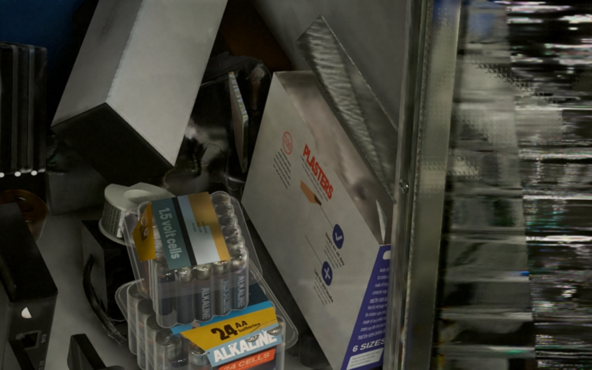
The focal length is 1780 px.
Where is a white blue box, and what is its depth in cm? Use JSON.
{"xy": [324, 196], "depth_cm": 99.1}
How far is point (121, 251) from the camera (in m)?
1.054
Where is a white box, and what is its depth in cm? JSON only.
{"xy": [152, 68], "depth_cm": 106.8}
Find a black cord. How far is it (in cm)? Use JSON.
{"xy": [95, 303], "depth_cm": 106.7}
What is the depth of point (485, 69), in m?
0.828
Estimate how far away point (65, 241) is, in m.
1.149
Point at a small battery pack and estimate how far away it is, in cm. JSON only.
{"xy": [206, 243], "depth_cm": 100.5}
